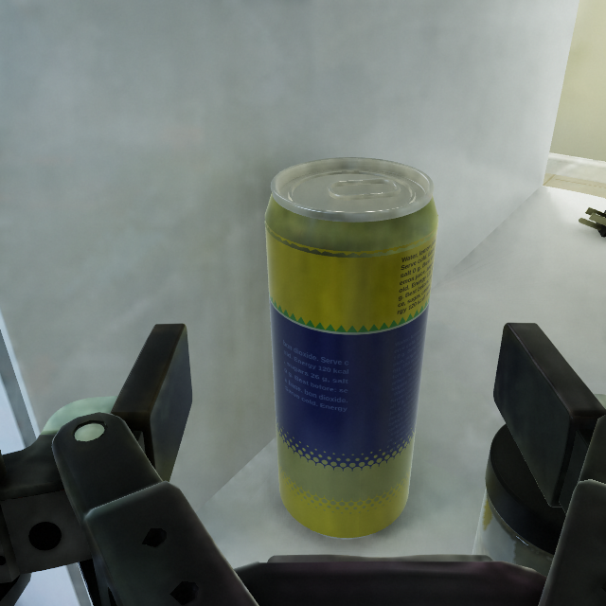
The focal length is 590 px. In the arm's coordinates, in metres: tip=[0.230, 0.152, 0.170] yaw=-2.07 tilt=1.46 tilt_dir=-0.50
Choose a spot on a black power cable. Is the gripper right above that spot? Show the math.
Black power cable: at (595, 215)
Going straight down, the gripper lands: below the picture
Error right in the picture ≈ 0.229 m
Error up in the picture ≈ 0.336 m
Picture right, in the arm's axes = (cos(yaw), sin(yaw)) = (cos(-2.07), sin(-2.07)) = (-0.479, -0.878)
Picture up, in the arm's axes = (-sin(yaw), cos(yaw)) = (0.878, -0.479)
Move = error right × picture right + error up × picture up = 0.229 × (-0.479, -0.878) + 0.336 × (0.878, -0.479) = (0.185, -0.362) m
Goal = tip + move = (0.230, 0.152) + (0.185, -0.362) = (0.415, -0.210) m
Length of the move = √(0.185² + (-0.362)²) = 0.407 m
Lined up (within 0.02 m)? 0.407 ≥ 0.02, so no
